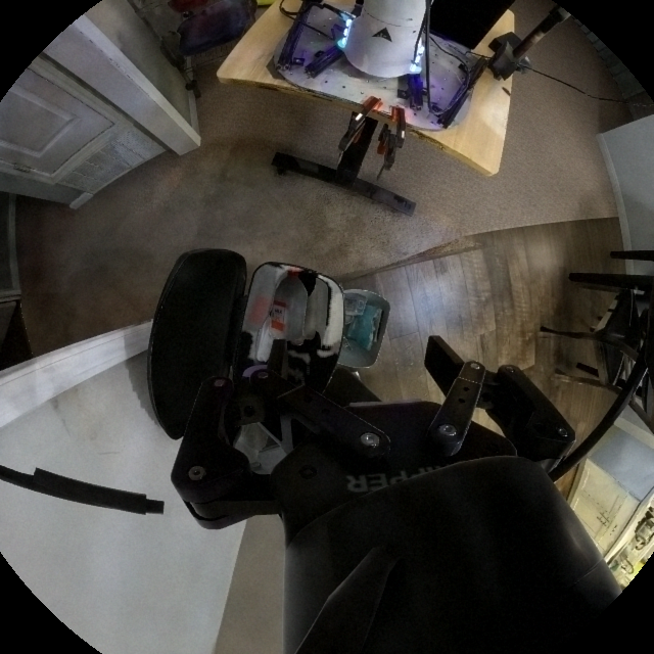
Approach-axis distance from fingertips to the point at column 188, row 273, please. 31.0cm forward.
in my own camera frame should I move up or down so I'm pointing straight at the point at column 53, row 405 Down, toward the point at column 53, row 405.
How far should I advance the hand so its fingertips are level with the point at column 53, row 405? 4.9cm more.
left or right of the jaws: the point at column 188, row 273 Hmm, left.
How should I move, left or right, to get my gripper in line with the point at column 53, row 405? I'm going with left.
